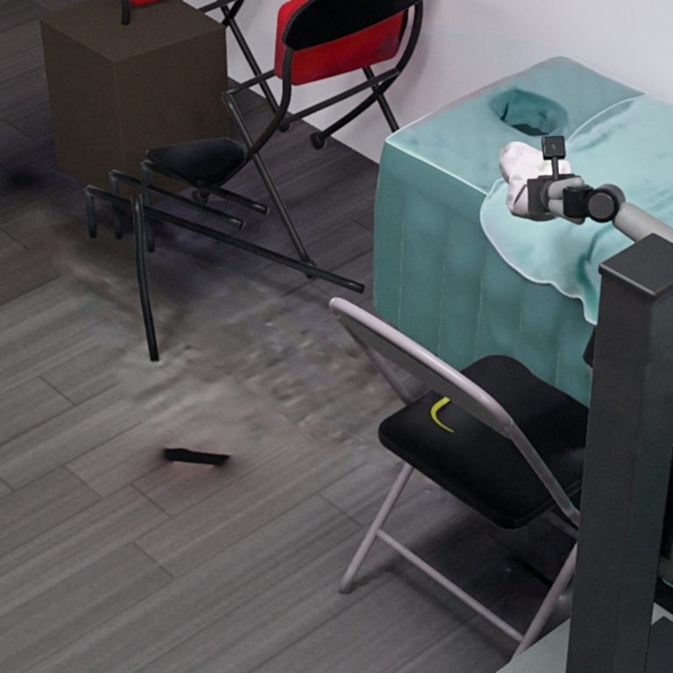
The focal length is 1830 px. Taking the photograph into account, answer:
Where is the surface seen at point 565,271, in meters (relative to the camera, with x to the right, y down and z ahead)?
(0.474, -0.135, 3.797)

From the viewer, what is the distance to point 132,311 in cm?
469.8

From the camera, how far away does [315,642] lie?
3.78 m

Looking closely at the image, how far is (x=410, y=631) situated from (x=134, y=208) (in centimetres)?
131.7

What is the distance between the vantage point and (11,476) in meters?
4.20

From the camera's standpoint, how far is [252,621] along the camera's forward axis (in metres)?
3.83

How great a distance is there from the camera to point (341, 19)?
449.5cm

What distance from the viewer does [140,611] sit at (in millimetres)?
3855

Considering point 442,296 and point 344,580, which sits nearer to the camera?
point 344,580

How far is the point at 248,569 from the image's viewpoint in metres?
3.95

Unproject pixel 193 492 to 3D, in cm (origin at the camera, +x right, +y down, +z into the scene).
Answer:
(-32.4, 35.2, 414.9)

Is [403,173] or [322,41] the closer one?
[403,173]

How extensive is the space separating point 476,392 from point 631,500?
363 millimetres

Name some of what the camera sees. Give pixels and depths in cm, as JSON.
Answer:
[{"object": "folding chair", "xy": [498, 414], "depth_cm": 314.9}]

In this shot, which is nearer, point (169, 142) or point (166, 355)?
point (166, 355)

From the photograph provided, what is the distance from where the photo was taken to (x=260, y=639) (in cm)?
378.7

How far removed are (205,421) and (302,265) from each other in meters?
0.50

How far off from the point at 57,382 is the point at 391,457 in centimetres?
85.7
